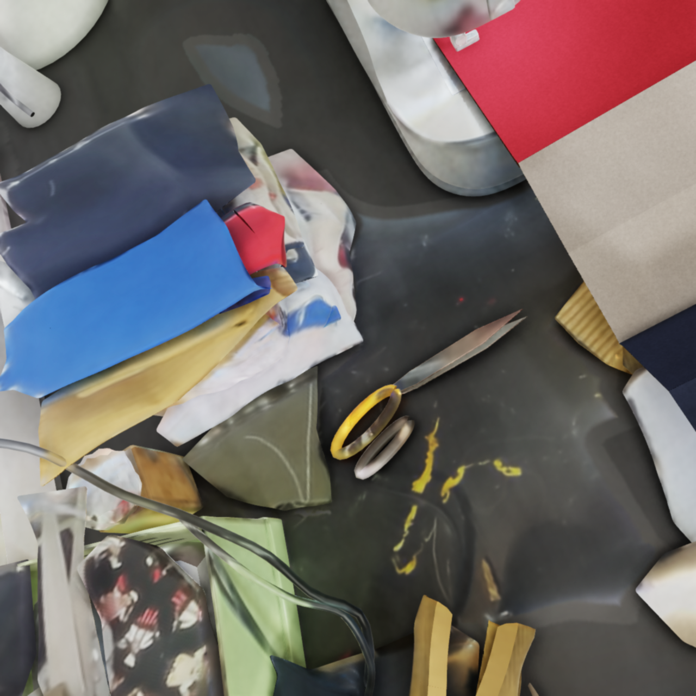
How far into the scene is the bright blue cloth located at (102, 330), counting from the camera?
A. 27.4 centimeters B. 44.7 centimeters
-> B. 44.7 centimeters
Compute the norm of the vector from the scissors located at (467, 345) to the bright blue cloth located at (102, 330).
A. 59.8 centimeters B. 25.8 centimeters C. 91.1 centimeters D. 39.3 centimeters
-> B. 25.8 centimeters
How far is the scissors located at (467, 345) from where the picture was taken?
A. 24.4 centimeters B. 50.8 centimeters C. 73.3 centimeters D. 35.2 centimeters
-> B. 50.8 centimeters
